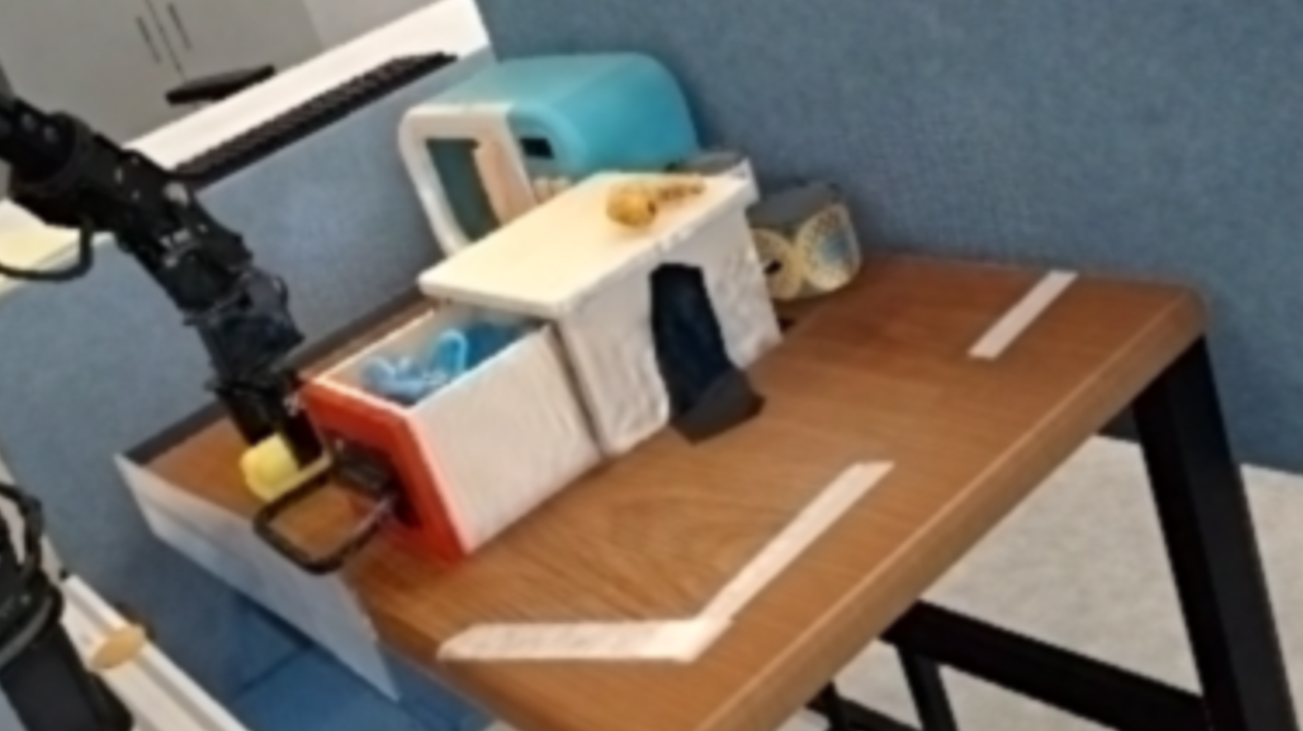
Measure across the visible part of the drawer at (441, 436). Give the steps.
True span ≈ 18.4 cm
Edge pixels: (263, 540), (571, 361)
Apparent span = √((571 − 263)² + (540 − 361)²) = 356 px
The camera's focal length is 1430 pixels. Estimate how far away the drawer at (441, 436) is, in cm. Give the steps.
Distance from the camera = focal length × true span ÷ apparent span = 1430 × 18.4 ÷ 356 = 73.9 cm
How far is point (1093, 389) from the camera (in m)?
0.677
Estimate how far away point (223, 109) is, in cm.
200.4
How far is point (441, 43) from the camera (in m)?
1.887
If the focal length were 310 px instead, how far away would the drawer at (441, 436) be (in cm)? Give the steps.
Distance from the camera = focal length × true span ÷ apparent span = 310 × 18.4 ÷ 356 = 16.0 cm
